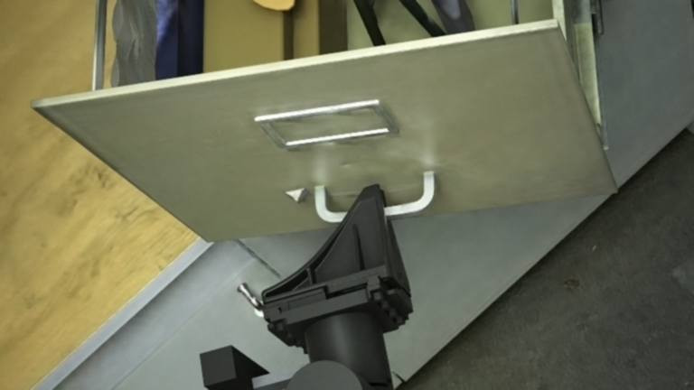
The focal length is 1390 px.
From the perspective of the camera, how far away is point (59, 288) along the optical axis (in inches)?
53.98

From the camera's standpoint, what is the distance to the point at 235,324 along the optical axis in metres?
1.577

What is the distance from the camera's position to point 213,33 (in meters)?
1.103

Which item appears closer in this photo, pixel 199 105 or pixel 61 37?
pixel 199 105

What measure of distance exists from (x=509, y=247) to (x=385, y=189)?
895 mm

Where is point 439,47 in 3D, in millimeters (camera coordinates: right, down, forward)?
(57, -91, 854)

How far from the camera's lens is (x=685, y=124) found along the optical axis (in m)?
2.060

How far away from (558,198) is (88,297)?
498 millimetres

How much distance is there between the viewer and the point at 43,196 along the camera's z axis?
1413 mm

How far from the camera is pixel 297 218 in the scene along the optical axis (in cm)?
114.4

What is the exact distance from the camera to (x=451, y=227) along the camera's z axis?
5.827 feet

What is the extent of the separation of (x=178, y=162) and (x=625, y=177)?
1164mm

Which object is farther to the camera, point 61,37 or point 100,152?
point 61,37

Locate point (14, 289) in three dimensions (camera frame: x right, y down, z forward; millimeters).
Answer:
(-330, 94, 1386)

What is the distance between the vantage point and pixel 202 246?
4.466 feet

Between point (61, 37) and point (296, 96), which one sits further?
point (61, 37)

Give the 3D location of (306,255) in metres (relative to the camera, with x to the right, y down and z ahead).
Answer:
(-0.045, 0.069, 1.572)

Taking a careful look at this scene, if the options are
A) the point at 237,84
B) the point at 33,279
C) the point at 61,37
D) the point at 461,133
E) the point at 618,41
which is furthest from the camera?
the point at 618,41

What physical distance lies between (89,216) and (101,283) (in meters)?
0.074

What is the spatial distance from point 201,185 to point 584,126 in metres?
0.295

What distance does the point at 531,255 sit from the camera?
2.033 metres

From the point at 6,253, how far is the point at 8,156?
0.349ft

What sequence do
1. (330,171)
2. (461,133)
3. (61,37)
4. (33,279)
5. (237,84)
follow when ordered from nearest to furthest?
1. (237,84)
2. (461,133)
3. (330,171)
4. (33,279)
5. (61,37)
